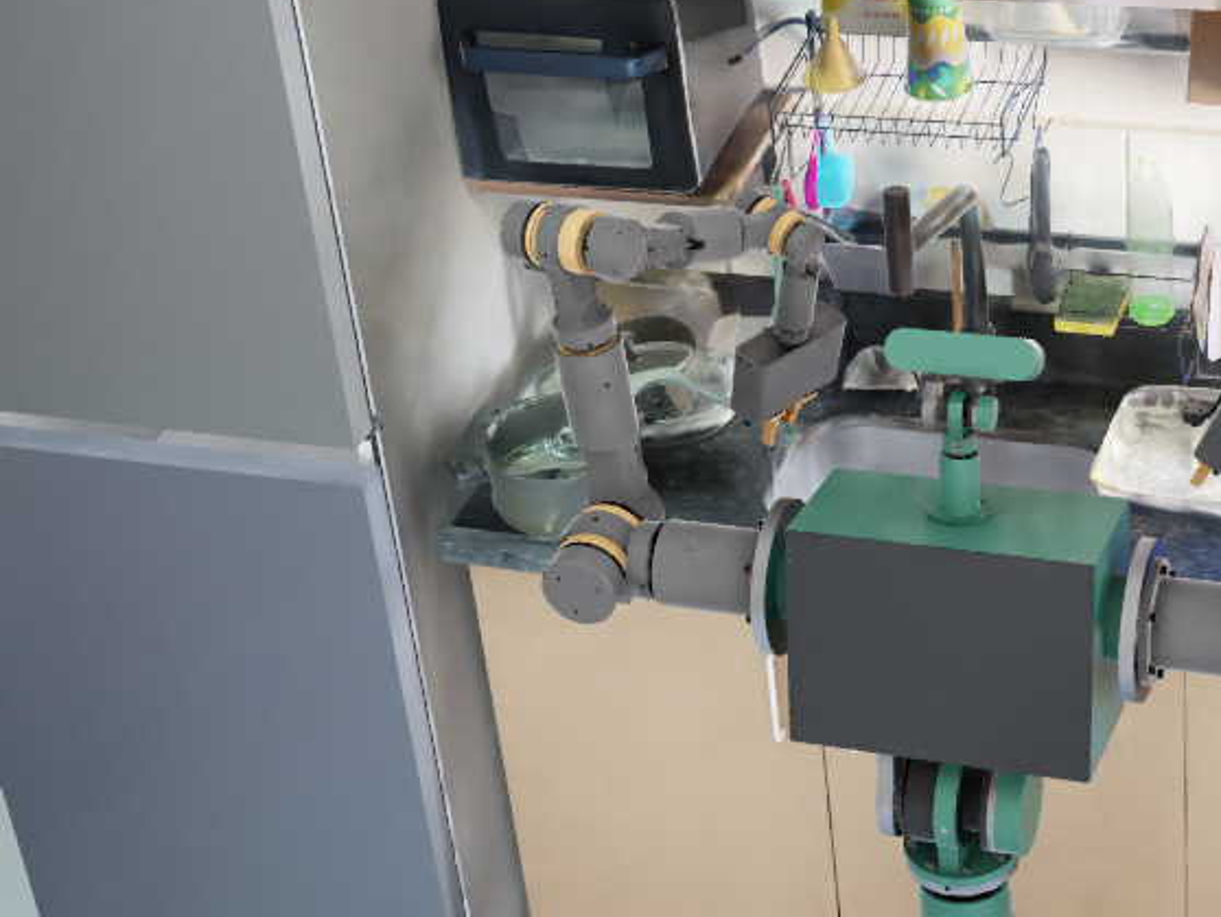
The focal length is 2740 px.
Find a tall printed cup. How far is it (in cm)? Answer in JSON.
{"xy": [948, 55], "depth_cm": 327.1}
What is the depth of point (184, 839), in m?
3.663
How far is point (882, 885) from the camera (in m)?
3.548
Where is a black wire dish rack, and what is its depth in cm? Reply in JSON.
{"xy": [810, 18], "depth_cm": 340.0}
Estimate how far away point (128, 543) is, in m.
3.402
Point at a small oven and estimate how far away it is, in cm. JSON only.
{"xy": [640, 55], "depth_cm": 317.0}
